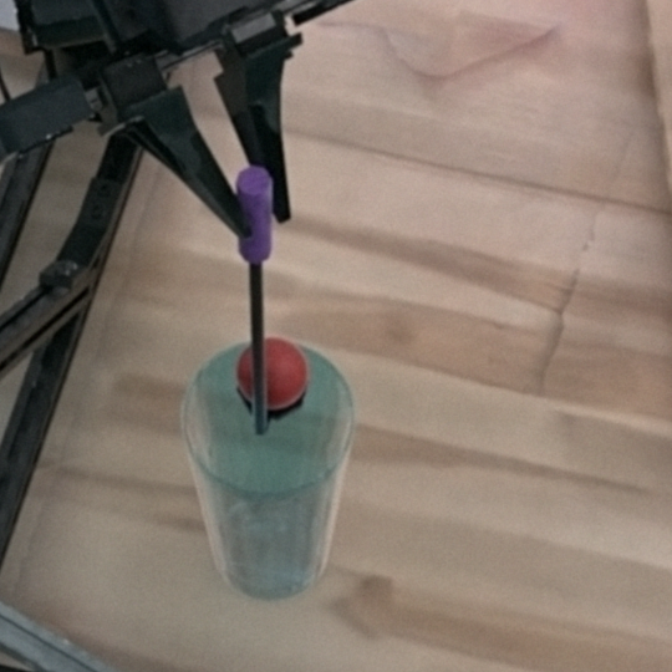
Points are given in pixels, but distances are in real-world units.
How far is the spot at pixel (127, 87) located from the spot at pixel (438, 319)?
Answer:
1.6 ft
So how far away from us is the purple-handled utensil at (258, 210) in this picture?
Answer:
3.4 ft
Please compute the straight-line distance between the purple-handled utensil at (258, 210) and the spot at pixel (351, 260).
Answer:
1.5 ft
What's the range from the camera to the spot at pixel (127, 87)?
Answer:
3.3 ft
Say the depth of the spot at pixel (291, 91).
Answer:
5.1 ft
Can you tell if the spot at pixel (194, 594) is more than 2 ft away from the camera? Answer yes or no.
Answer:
yes
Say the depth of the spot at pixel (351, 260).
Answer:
4.9 ft
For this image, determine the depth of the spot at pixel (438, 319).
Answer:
4.8 ft
